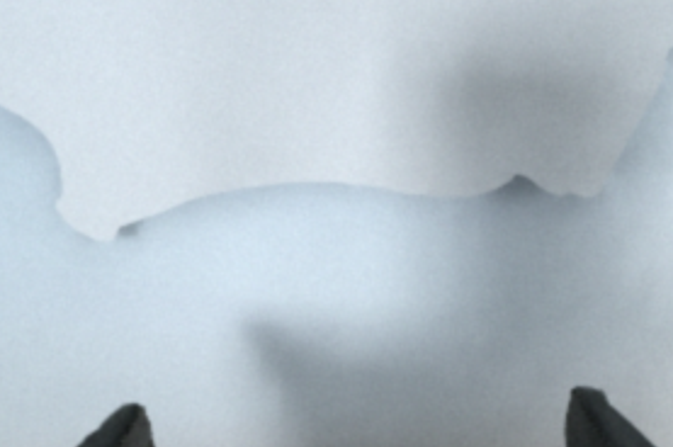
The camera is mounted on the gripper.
Wrist-cam up/down from the gripper's centerline toward the surface at x=501, y=108	up
the surface at x=535, y=346 side-to-side offset relative to the gripper	5cm to the right
the surface at x=501, y=108 forward offset from fingertips along the gripper's axis	3cm
TCP delta to the surface at x=555, y=256	5cm to the right, 0cm up, 4cm forward
the surface at x=501, y=108 side relative to gripper (left/right)	right
forward distance from fingertips along the gripper's axis to the surface at x=535, y=346	4cm
